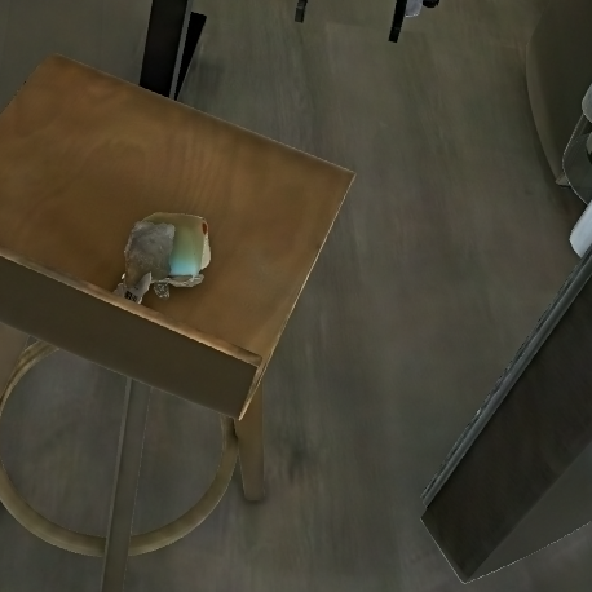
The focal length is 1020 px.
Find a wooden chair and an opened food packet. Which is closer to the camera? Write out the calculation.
Wooden chair: pixel (93, 173), depth ≈ 99.2 cm
Opened food packet: pixel (179, 242), depth ≈ 88.8 cm
Comparison: 88.8 < 99.2
Answer: opened food packet
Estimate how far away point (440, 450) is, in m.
1.54
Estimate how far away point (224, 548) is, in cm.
138.5
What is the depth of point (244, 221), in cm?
98.3
